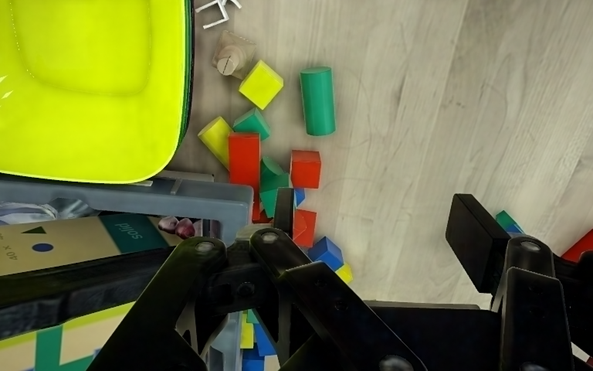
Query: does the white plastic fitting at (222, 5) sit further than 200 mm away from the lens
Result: yes
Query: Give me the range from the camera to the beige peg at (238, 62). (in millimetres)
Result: about 341 mm
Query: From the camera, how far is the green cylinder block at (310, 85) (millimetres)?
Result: about 359 mm
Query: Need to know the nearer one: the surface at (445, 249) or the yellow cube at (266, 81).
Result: the yellow cube at (266, 81)
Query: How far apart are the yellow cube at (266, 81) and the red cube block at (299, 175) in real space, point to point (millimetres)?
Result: about 98 mm
